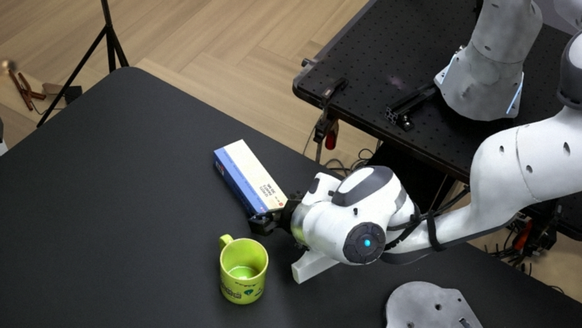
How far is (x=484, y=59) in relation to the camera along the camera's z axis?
1.123 meters

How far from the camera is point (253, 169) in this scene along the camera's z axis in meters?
1.240

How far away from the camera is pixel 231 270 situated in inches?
44.20

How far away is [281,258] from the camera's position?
1160mm

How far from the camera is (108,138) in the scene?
1313mm

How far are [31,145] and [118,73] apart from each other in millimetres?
287

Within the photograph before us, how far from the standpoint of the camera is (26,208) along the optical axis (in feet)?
3.859

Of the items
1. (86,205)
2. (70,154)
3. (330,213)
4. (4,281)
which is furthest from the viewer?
(70,154)

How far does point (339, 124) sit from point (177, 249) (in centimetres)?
143.2

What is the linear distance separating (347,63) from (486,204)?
601 millimetres

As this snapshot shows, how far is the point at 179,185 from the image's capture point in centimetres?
124.9

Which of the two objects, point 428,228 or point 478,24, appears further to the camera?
point 478,24

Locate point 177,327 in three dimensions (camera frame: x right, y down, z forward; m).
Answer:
(-0.204, 0.292, 1.049)

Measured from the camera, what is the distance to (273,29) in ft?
9.305

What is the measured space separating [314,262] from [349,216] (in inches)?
7.15

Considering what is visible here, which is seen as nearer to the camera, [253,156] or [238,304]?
[238,304]

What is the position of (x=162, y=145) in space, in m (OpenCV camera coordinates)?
(-0.289, -0.041, 1.315)

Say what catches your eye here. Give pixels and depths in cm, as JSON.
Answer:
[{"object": "yellow green mug", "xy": [238, 288], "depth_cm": 104.0}]
